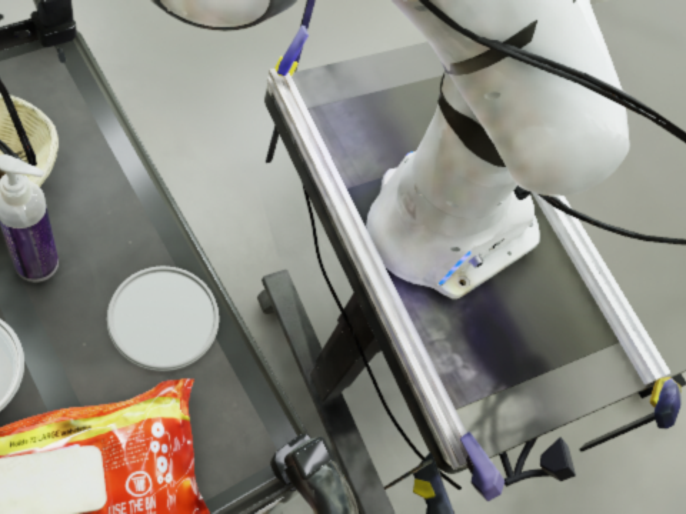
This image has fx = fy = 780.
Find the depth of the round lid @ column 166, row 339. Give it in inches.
Its depth is about 33.4in.
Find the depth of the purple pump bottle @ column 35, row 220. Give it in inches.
Its depth is about 28.8in.
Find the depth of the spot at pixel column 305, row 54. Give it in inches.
Its depth is about 83.8in.
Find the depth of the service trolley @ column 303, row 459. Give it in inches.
Its depth is about 29.8in.
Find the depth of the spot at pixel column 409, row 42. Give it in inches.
Its depth is about 87.9in.
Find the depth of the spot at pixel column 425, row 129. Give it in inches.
Its depth is about 42.2in.
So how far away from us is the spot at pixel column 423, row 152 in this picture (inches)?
It's roughly 32.0in from the lens.
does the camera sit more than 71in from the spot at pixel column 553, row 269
no
